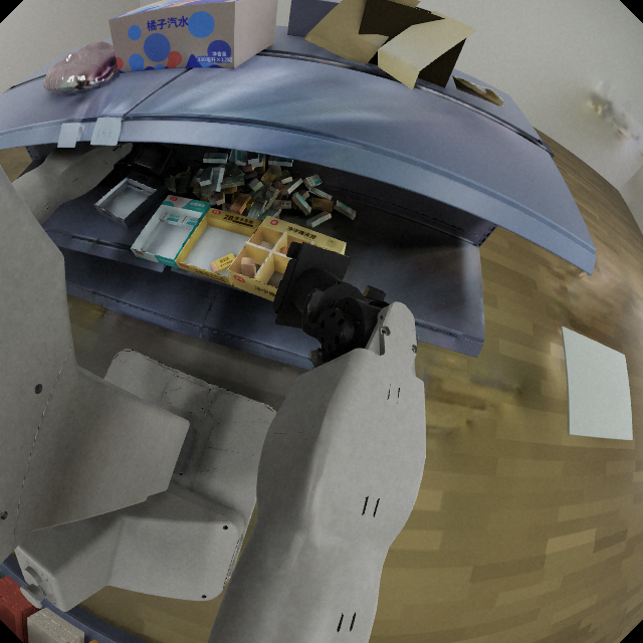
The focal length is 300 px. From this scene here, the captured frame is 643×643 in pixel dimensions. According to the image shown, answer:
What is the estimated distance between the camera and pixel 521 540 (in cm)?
83.2

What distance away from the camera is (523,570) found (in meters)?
0.768

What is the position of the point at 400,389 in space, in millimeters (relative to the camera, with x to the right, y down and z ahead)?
(54, 46, 197)

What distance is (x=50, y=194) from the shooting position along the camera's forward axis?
0.335m

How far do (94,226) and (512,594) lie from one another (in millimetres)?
1965

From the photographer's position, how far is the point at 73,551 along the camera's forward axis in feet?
0.761

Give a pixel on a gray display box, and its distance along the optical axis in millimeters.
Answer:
(126, 196), 622 millimeters

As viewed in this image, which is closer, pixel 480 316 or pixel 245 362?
pixel 480 316

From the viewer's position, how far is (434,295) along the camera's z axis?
2.052ft

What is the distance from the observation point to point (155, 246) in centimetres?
57.3

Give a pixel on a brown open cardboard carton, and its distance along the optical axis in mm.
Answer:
(371,35), 392 mm

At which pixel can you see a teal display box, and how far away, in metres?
(162,235), 0.587 metres

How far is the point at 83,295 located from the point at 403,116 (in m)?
1.159

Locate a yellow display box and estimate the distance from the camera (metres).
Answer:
[233,236], 0.609 metres

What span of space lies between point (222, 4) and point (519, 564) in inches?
73.41

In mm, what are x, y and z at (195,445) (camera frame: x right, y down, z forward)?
(-306, 301, 648)

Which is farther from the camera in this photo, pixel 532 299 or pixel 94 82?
pixel 532 299

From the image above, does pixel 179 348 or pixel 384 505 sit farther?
pixel 179 348

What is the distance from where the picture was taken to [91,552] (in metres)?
0.261

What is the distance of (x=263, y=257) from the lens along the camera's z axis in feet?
1.818

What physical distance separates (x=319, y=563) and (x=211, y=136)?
404 millimetres
